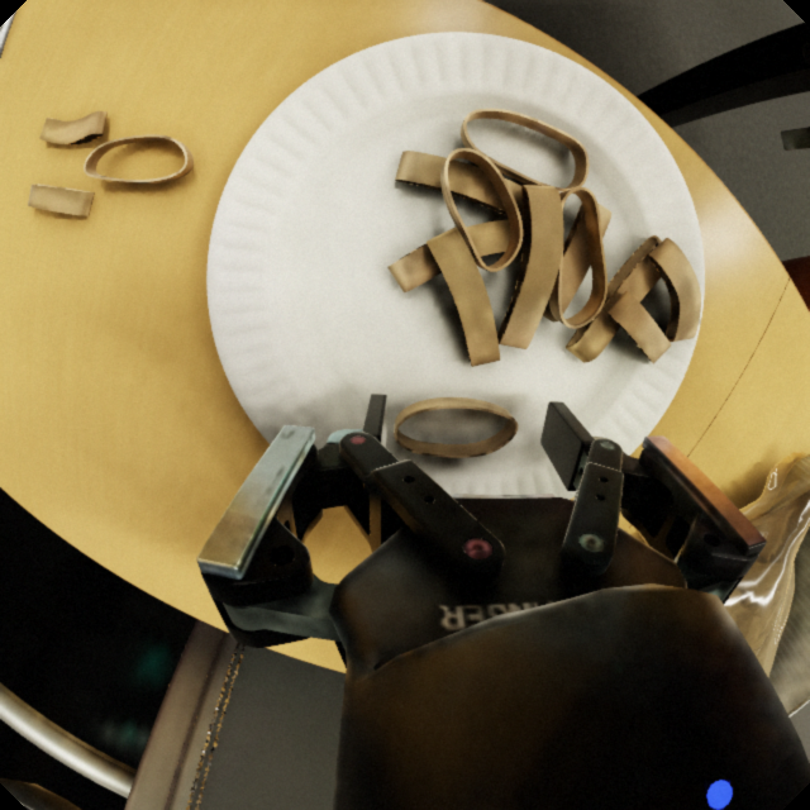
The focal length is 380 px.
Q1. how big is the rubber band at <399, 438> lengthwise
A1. ~6 cm.

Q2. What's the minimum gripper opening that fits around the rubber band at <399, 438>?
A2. ~3 cm.

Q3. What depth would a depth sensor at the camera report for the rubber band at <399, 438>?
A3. ~17 cm.

